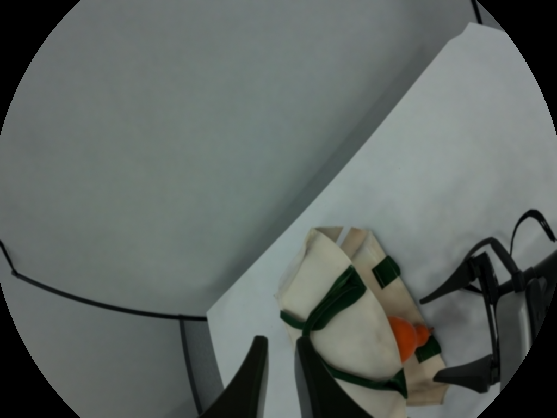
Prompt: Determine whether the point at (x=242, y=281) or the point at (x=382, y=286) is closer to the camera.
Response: The point at (x=382, y=286)

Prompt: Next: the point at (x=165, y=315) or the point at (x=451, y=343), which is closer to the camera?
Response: The point at (x=451, y=343)

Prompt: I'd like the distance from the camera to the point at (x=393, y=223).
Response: 306 millimeters

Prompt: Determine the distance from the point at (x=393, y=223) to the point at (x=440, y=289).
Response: 174 millimeters

